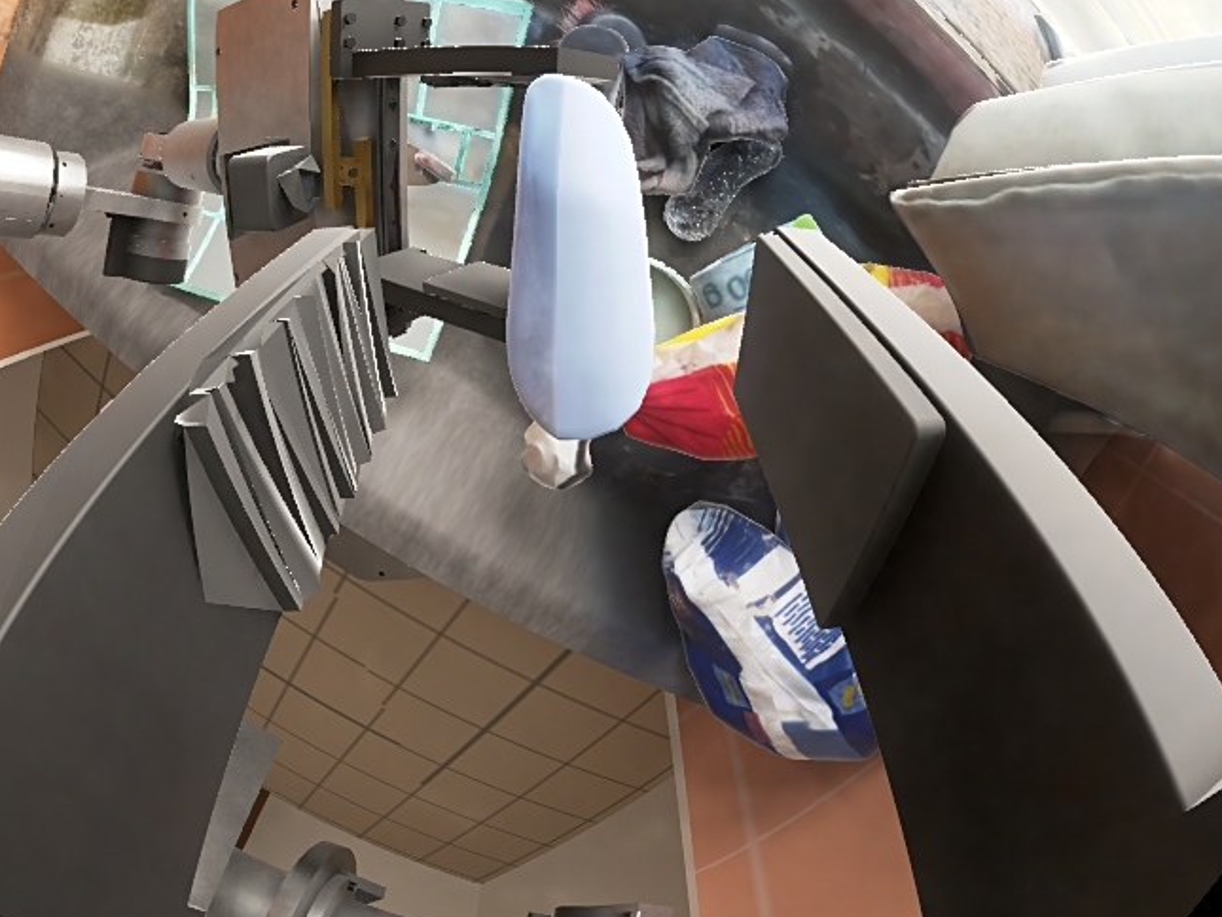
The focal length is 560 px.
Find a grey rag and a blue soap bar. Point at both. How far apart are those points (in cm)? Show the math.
Grey rag: pixel (696, 91), depth: about 35.6 cm
Blue soap bar: pixel (595, 372), depth: about 10.2 cm
Offset across the image: about 21.8 cm
Depth offset = 35.6 - 10.2 = 25.4 cm
Straight-line distance = sqrt(offset across the image^2 + depth offset^2) = sqrt(21.8^2 + 25.4^2) = 33.5 cm
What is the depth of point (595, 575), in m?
0.483
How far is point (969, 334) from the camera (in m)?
0.294
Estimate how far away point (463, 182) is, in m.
0.459
